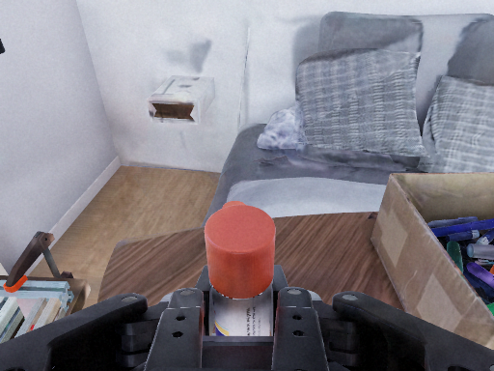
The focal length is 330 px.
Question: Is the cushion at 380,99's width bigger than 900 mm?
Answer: No

